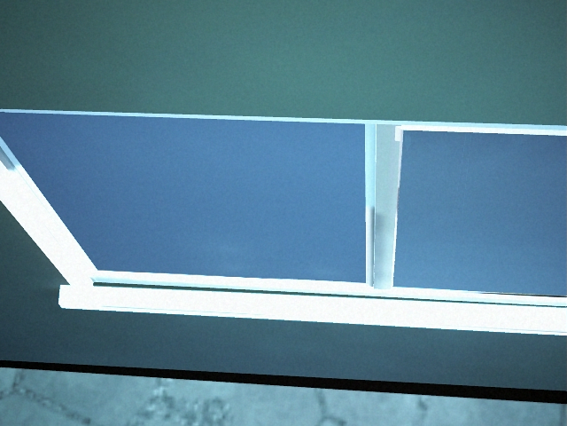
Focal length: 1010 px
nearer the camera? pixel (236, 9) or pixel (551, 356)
pixel (236, 9)
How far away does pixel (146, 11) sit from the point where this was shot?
1.43 metres
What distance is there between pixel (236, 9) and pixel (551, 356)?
1.85 metres
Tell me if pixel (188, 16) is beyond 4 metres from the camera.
no
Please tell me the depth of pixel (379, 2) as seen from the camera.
1.37 metres
